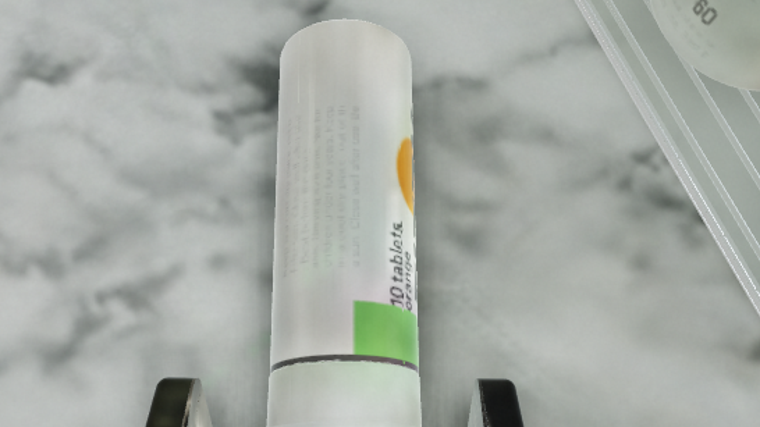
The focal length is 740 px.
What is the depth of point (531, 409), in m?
0.162
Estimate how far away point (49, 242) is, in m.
0.161
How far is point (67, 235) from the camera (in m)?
0.161
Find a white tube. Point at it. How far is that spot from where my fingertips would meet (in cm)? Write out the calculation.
Where the fingertips would meet: at (337, 396), depth ≈ 14.0 cm
White tube: at (322, 287), depth ≈ 13.3 cm
Ahead = object depth - fingertip depth = 13.3 - 14.0 = -0.7 cm
Right of the fingertips ≈ -0.3 cm
Down from the fingertips ≈ -2.1 cm
Total distance = √(ahead² + right² + down²) = √((-0.7)² + (-0.3)² + (-2.1)²) = 2.2 cm
